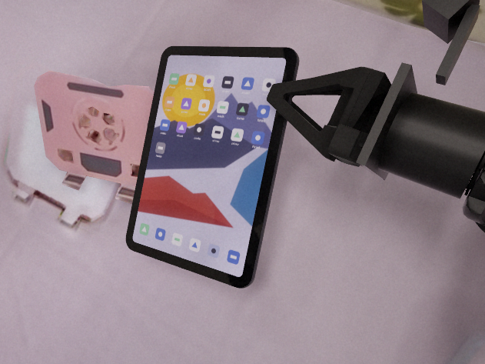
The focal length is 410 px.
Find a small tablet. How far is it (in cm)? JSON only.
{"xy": [214, 146], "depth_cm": 36.5}
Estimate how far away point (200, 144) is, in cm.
37.3
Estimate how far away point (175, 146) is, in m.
0.39
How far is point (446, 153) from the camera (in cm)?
25.2
